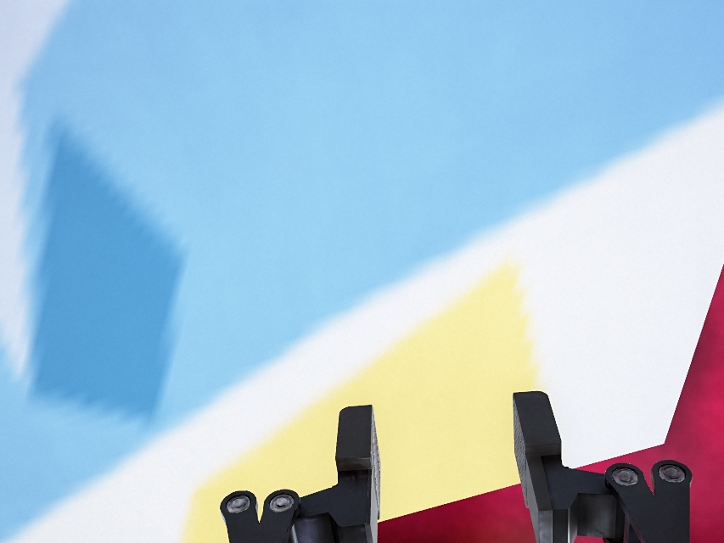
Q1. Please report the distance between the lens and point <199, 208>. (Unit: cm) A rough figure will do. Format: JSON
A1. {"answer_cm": 23}

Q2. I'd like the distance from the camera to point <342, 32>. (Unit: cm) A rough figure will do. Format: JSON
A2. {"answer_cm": 22}

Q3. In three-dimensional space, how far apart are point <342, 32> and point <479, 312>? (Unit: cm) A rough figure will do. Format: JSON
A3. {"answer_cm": 9}

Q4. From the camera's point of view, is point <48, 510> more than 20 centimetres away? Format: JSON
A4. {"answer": true}

